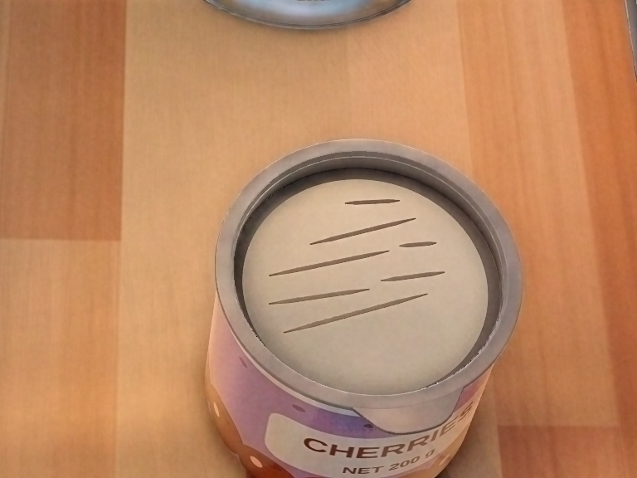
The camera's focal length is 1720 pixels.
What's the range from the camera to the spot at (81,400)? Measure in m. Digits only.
0.395
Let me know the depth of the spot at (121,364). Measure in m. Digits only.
0.401
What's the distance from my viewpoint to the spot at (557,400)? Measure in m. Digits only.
0.408
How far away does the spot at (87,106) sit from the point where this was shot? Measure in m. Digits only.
0.436
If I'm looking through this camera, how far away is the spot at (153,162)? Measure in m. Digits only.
0.430
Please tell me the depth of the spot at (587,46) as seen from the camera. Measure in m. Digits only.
0.462
